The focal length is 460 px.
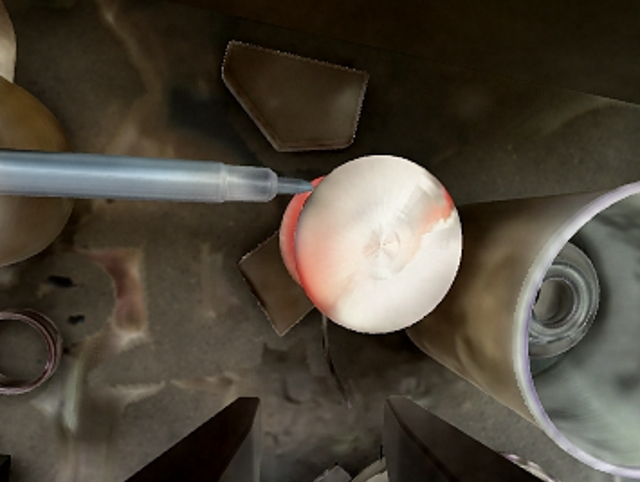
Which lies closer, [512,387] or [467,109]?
[512,387]

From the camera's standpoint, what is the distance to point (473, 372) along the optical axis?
161 mm

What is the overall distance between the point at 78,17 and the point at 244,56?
71mm

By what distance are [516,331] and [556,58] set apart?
1.040 feet

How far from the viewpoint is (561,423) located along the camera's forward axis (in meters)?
0.161

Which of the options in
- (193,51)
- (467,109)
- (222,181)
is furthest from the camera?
(467,109)

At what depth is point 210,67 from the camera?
0.204 m

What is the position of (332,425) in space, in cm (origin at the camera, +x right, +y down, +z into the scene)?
(0.6, 9.1, 22.0)

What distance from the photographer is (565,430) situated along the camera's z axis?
0.153 metres

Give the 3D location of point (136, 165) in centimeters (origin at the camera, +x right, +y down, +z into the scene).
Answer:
(-4.5, -1.8, 11.3)

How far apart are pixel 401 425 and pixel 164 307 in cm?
15.8

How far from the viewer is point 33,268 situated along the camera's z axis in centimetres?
19.4

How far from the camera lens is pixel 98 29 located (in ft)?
0.643

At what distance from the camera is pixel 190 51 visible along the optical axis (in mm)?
203

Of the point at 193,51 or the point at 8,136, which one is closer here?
the point at 8,136

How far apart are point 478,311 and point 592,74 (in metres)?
0.322

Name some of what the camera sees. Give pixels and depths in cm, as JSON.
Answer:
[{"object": "metal ring", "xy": [51, 333], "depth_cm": 18.8}, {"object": "red spool", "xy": [345, 228], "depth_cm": 14.5}, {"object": "small metal plate", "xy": [292, 302], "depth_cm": 20.9}]

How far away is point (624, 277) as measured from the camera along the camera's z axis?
0.191 m
